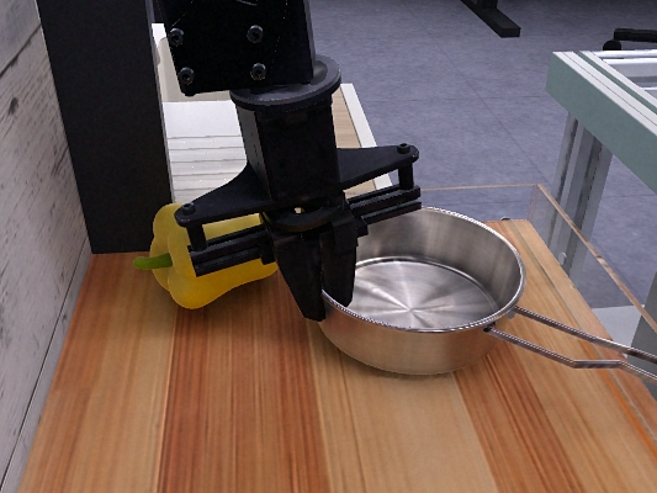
[request] distance camera the surface at (535, 100)
Use inches. Number only.
[reply] 78.1
[request] How far away from the viewer does the surface at (443, 350) sit? Use inches. Number only.
[reply] 11.0
[request] How far back from the lens is the silver pan seen at (416, 311)? Use inches. Number only.
[reply] 12.8
[request] Any idea how far the surface at (220, 206) is from the silver pan seen at (416, 311)? Use inches. Number only.
[reply] 4.5
[request] If I'm looking through this camera, how far away is the surface at (194, 43)? Use inches. Number only.
[reply] 8.4
[request] nearer the camera? the surface at (429, 126) or the surface at (416, 70)
[reply] surface at (429, 126)
[request] Find the distance between the surface at (354, 77) and the camera. Use inches. Number only.
[reply] 83.9
